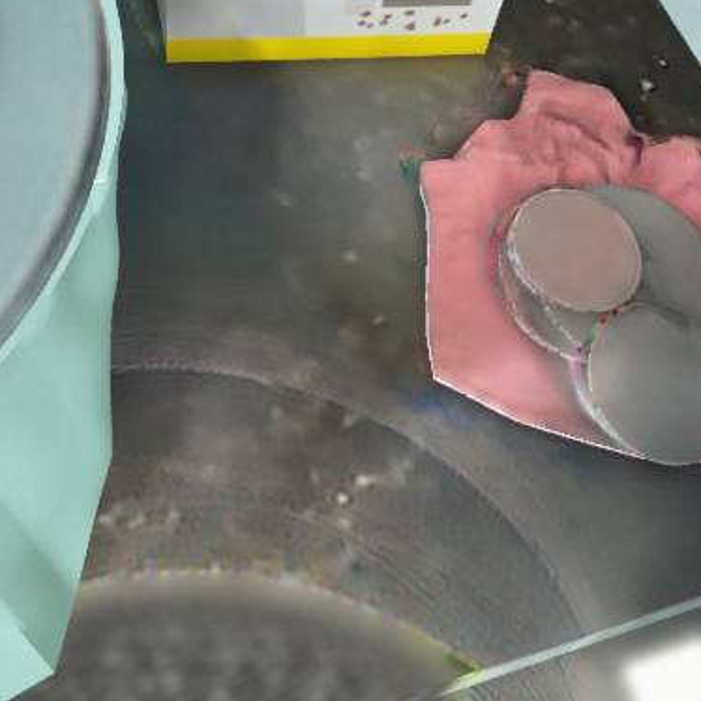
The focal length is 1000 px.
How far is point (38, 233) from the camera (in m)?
0.178
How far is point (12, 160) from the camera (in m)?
0.183
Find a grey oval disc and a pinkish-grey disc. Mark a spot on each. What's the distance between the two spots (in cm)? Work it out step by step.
Grey oval disc: at (658, 394), depth ≈ 39.3 cm
Pinkish-grey disc: at (595, 270), depth ≈ 41.2 cm
Difference across the image ≈ 5.4 cm
Depth difference = 41.2 - 39.3 = 1.9 cm
Straight-line distance = √(difference across the image² + depth difference²) = √(5.4² + 1.9²) = 5.7 cm
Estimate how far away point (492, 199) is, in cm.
42.9
